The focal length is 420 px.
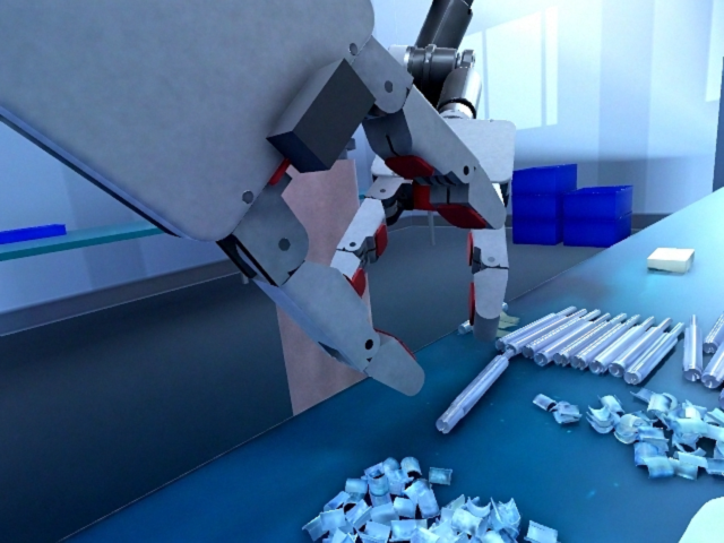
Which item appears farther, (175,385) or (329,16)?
(175,385)

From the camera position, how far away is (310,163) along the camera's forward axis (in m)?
0.178

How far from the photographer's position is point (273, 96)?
17.9 cm

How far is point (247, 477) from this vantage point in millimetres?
268

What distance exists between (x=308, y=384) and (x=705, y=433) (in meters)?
0.516

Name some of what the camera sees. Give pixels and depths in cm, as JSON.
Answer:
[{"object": "clear tube", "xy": [655, 334], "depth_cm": 38.1}, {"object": "small curved plastic scrap", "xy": [430, 507], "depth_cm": 22.5}]

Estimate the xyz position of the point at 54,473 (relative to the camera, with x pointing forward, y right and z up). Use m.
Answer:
(1.350, -0.980, -0.645)

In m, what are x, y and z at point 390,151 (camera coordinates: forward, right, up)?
(0.252, 0.017, 0.072)

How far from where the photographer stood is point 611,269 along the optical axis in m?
0.630

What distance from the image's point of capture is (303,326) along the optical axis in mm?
236

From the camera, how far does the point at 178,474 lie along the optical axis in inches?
50.45

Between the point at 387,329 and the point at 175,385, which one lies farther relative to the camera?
the point at 387,329

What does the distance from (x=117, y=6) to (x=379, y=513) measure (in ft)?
0.803

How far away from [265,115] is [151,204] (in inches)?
2.34

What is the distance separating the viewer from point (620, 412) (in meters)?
0.293

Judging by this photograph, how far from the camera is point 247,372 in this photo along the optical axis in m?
1.923

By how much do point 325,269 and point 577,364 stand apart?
26.4 centimetres

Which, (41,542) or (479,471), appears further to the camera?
(41,542)
